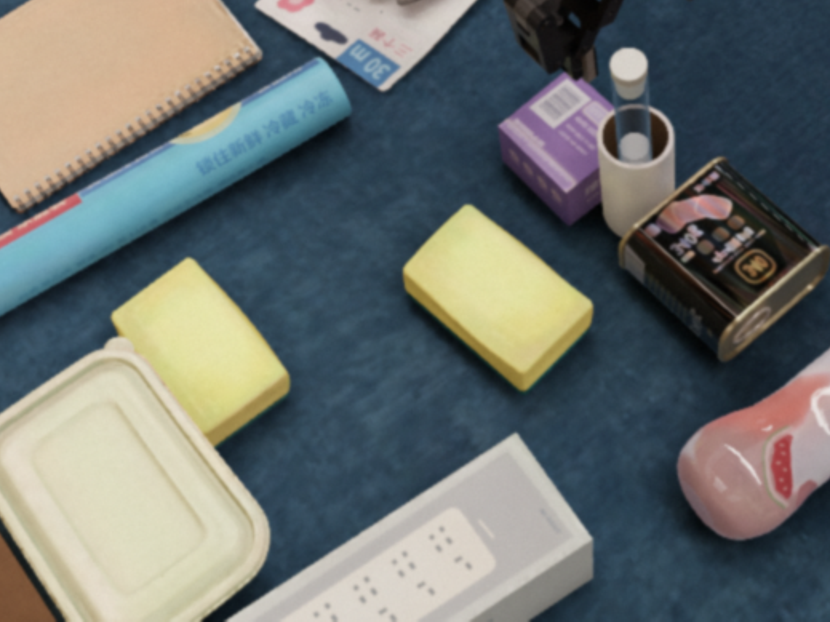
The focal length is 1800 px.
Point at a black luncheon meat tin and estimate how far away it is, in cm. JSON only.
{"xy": [725, 290], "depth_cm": 109.7}
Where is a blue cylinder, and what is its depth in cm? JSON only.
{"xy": [234, 147], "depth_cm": 121.4}
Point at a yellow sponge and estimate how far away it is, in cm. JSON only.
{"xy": [477, 280], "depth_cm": 114.0}
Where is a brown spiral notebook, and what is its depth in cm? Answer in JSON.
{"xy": [120, 53], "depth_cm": 130.6}
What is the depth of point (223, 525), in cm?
105.3
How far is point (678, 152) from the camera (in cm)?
120.7
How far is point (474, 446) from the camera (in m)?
1.12
